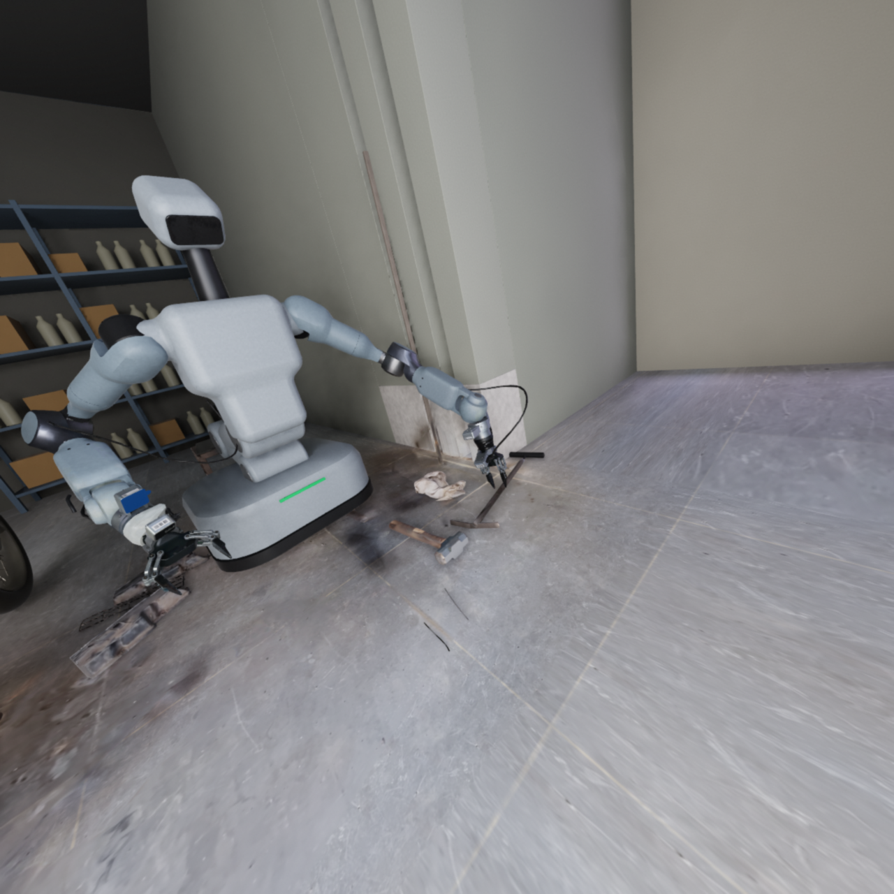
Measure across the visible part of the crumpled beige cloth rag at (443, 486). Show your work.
Real size: about 20.0 cm
Edge pixels: (414, 486), (464, 486)
Size in the image = 464 - 414 = 50 px
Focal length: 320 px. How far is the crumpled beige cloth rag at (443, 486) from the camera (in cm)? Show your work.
Depth = focal length * real size / size in the image = 320 * 20.0 / 50 = 128.0 cm
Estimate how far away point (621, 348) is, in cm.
205.0
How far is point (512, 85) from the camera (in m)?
1.176
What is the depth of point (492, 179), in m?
1.174
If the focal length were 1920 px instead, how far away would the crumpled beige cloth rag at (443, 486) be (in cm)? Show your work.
Depth = focal length * real size / size in the image = 1920 * 20.0 / 50 = 768.0 cm
